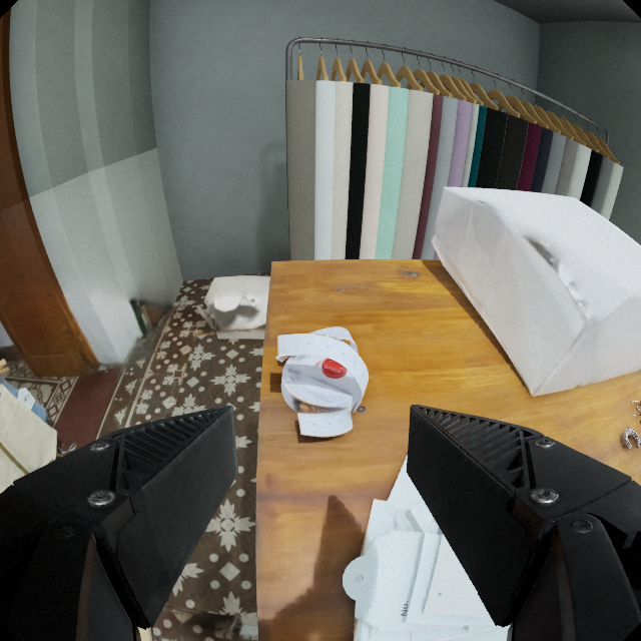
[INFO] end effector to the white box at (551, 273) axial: 11.4 centimetres
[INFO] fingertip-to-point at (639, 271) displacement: right: 35.7 centimetres, then up: 10.0 centimetres, then forward: 9.3 centimetres
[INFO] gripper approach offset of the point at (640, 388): 12.6 centimetres
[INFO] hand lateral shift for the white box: right: 21.3 centimetres
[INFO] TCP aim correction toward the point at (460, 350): right: 14.7 centimetres, then up: 1.6 centimetres
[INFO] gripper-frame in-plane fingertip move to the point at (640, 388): right: 41.9 centimetres, then down: 4.3 centimetres
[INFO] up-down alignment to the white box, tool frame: up: 8.9 centimetres
